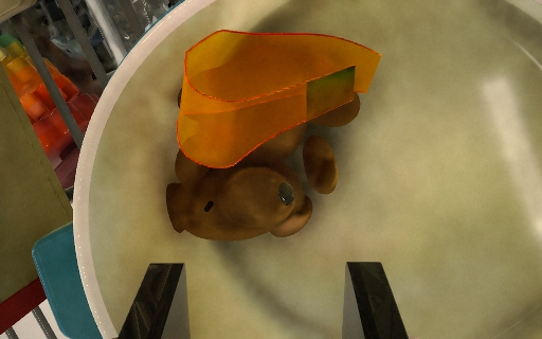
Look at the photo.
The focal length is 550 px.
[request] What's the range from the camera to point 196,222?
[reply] 15.4 cm from the camera.
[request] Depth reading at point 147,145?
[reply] Estimated at 14.1 cm.
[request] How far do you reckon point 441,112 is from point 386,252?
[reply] Straight line: 4.5 cm.
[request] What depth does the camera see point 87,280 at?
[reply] About 12.7 cm.
